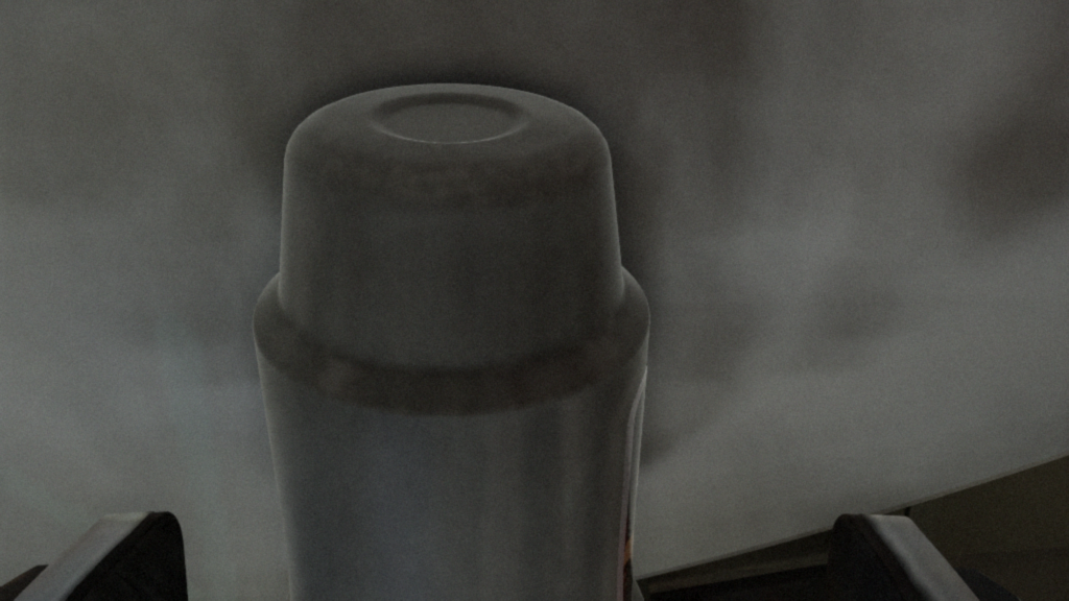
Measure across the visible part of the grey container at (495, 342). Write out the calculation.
Physical span ≈ 3.6 cm
Edges: (254, 342), (648, 342)
Span in pixels = 648 - 254 = 394 px
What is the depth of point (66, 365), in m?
0.118
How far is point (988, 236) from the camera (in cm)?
10.9
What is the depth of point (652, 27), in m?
0.094
